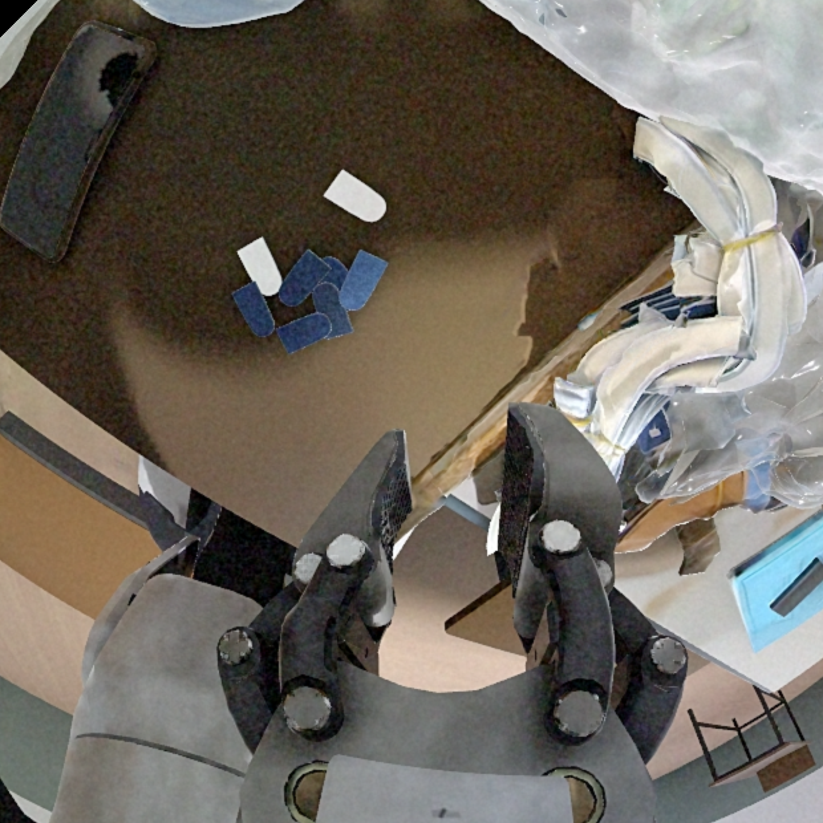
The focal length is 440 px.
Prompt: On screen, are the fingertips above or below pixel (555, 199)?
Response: Below.

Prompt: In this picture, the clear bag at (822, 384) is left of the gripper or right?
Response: Right.

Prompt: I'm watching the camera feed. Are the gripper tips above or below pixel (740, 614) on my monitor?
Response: Above.

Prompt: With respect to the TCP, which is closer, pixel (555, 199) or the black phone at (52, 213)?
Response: Pixel (555, 199).

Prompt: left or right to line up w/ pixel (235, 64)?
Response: Left.

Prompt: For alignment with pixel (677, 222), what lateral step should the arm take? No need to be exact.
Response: Right by 14 cm.

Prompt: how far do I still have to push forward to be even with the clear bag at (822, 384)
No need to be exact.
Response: ~8 cm.

